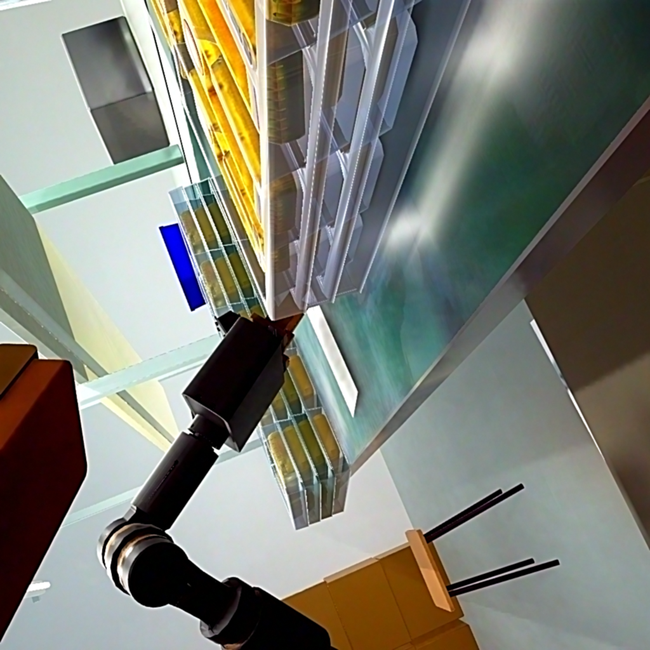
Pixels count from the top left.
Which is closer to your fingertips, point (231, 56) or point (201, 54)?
Should be point (231, 56).

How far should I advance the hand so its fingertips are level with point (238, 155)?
0.394 metres in the pointing direction.

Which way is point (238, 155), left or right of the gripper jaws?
Left, I think.

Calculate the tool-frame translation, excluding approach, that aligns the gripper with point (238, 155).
Shift 0.068 metres left and 0.068 metres down.

